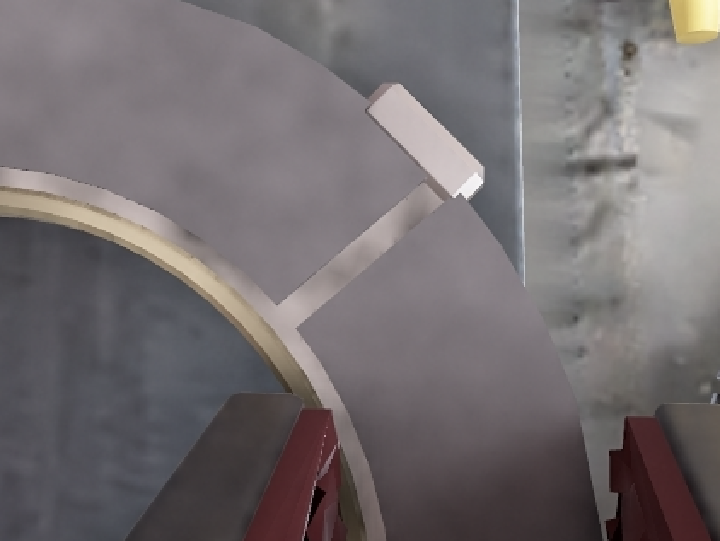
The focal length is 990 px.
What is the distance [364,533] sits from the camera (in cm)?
7.1

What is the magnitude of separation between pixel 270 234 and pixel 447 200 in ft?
0.044

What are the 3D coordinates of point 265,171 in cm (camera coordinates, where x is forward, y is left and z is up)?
(7.4, 0.7, 0.7)

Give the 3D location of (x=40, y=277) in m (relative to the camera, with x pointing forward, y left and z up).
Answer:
(0.109, 0.034, -0.001)

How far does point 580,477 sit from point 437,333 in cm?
1.5

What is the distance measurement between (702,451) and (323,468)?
0.023 metres

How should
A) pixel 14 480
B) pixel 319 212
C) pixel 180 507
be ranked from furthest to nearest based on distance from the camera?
pixel 14 480 > pixel 319 212 > pixel 180 507

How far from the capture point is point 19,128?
7.6 cm

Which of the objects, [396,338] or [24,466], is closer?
[396,338]

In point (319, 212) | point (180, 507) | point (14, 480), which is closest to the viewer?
point (180, 507)

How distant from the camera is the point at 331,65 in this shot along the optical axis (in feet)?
0.355

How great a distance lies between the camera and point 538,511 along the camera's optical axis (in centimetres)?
7.0

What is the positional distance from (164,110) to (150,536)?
36 mm

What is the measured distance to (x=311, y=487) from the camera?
0.189 feet

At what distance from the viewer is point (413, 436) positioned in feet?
0.234

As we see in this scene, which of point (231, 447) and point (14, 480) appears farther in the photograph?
point (14, 480)

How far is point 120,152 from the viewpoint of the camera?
0.076 metres

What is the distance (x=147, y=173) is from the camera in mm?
75

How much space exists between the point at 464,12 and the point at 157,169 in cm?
4.6

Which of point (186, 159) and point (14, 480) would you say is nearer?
point (186, 159)

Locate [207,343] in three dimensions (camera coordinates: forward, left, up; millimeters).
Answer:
(106, 16, -8)

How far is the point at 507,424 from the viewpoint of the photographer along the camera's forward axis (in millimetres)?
71
